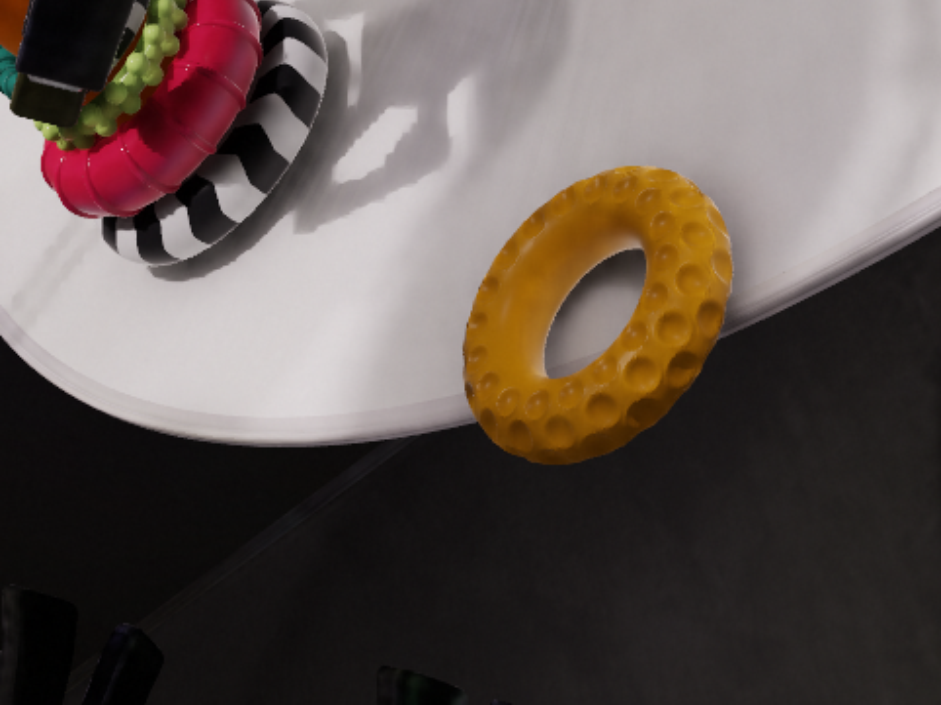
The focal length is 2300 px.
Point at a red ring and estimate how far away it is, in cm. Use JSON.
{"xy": [219, 92], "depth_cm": 75.6}
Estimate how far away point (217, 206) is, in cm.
76.5
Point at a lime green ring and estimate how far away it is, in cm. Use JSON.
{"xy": [163, 20], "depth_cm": 76.0}
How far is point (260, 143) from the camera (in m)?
0.763
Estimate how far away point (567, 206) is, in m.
0.637
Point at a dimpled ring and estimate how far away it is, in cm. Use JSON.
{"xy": [694, 225], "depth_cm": 60.2}
